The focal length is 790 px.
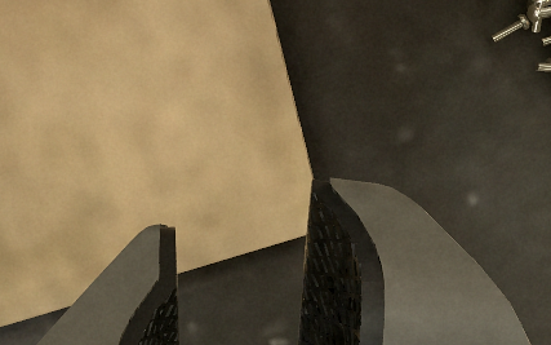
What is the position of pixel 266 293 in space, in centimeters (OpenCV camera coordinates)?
(-0.3, 3.9, 25.1)

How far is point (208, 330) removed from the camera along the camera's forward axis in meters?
0.252

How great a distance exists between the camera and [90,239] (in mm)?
220

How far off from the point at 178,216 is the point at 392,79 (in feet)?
0.243

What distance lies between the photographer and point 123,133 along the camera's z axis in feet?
0.694

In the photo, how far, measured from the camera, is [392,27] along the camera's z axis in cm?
22.8

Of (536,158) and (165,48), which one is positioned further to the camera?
(536,158)

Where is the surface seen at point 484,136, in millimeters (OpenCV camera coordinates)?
(64, -11, 245)

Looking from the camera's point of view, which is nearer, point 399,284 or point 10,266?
point 399,284

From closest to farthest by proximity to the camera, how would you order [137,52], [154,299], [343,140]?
[154,299]
[137,52]
[343,140]

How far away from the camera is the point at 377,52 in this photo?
23.0 centimetres

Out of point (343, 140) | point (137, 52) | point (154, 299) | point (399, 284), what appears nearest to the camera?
point (399, 284)

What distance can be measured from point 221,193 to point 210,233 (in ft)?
0.041

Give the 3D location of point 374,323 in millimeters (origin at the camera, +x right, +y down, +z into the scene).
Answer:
(11, 17, 88)

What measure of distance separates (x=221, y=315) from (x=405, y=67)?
0.315 ft

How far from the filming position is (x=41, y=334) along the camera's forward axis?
9.57 inches

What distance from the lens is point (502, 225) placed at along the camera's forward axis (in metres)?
0.256

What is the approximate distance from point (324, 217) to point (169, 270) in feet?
0.088

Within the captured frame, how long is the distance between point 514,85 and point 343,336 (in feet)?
0.514

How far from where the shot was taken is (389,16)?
227 mm

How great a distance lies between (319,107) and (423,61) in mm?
33

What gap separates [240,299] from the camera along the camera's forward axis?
0.821 feet

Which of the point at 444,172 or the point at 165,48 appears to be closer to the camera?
the point at 165,48
